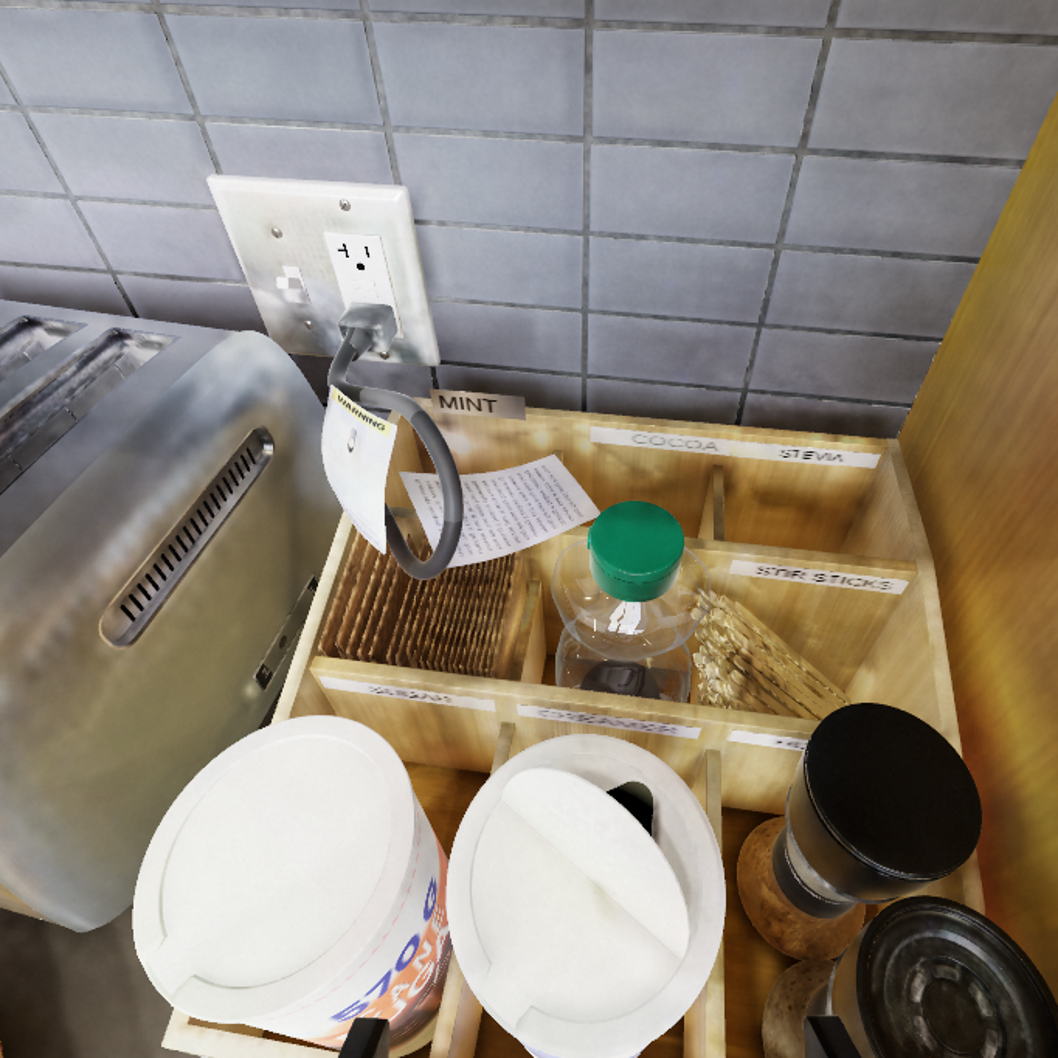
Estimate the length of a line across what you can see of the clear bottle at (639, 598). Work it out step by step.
Physical size ~ 7.0 cm
Opposite edges: (550, 587), (708, 608)
Size in pixels = sqrt((708 - 550)**2 + (608 - 587)**2) = 159 px
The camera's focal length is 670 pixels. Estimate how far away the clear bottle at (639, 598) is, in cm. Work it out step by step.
Depth = focal length * physical size / size in pixels = 670 * 7.0 / 159 = 29.5 cm
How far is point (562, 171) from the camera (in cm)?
32.8
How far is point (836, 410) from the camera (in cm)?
40.5
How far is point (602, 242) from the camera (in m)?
0.351
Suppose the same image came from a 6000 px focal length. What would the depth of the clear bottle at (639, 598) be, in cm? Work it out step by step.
Depth = focal length * physical size / size in pixels = 6000 * 7.0 / 159 = 264.2 cm
